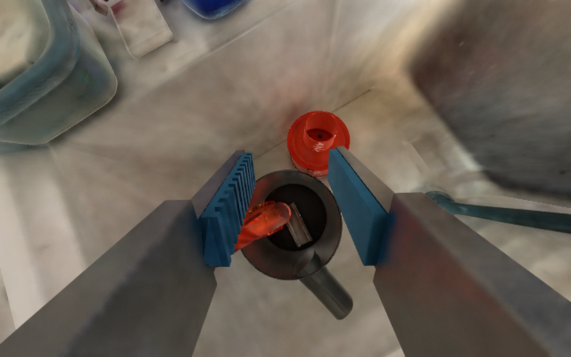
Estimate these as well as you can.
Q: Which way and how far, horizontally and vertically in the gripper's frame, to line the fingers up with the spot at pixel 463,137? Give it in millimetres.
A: 302 to the right, 48 down
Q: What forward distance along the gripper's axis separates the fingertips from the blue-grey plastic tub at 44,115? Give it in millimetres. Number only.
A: 76
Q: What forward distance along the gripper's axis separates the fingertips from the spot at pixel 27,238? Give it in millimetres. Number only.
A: 28
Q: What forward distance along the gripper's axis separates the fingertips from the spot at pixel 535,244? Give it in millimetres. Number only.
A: 100
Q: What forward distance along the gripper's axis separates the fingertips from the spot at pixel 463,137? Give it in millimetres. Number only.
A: 247
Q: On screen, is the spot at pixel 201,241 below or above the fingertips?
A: below
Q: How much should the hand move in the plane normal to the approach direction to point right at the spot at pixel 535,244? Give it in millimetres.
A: 311 to the right, 146 down
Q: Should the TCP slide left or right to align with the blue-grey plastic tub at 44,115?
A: left
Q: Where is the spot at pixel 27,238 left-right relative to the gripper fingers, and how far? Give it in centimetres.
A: 20.2 to the left
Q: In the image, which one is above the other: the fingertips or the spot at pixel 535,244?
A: the fingertips
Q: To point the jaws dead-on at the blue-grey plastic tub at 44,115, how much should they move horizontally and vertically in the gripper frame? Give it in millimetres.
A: 197 to the left, 12 up
